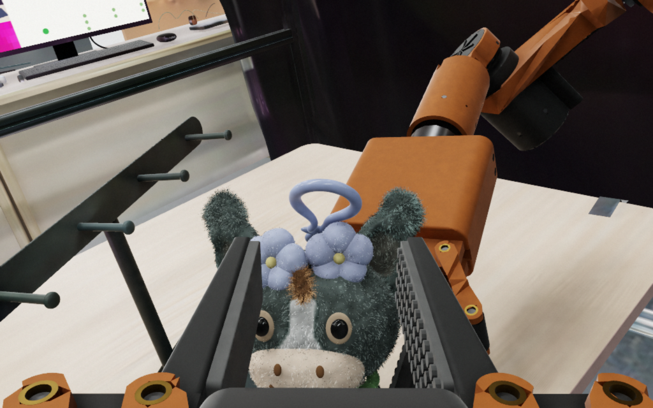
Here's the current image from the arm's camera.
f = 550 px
The distance from the camera to the black peg rack at (68, 232) is 13.1 inches.
From where the picture was taken, pixel (143, 277) is about 25.3 inches away.
The depth of pixel (351, 292) is 8.5 inches.
